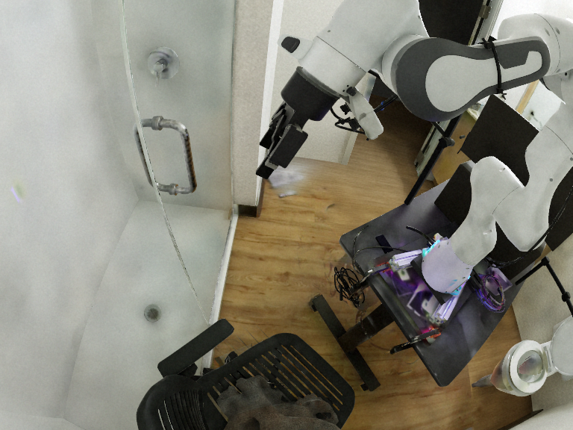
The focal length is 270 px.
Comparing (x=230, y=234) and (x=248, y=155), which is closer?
(x=248, y=155)

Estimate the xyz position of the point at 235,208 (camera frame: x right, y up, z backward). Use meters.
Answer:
(-0.339, 0.042, -1.746)

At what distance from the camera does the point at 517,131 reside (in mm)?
656

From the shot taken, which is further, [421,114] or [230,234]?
[230,234]

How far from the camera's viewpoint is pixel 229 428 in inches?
24.12

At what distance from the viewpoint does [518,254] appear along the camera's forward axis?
2.344 feet

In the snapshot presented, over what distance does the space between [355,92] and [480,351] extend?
1899 mm

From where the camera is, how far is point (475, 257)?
1.830ft

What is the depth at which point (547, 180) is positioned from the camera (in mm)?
357

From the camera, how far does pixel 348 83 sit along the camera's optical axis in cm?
31.7

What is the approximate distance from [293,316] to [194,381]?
855 millimetres

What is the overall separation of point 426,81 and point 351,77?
0.370 ft

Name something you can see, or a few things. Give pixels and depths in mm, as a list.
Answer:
- glass shower door (187, 57): 553 mm
- grey towel (321, 406): 706 mm
- black chair (182, 382): 525 mm

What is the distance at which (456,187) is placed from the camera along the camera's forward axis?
917 mm

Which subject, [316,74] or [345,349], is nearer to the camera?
[316,74]

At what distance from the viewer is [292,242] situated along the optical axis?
5.634 ft

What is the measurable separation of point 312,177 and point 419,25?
74.51 inches

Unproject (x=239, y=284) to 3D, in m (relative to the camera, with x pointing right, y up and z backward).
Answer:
(-0.271, -0.400, -1.476)
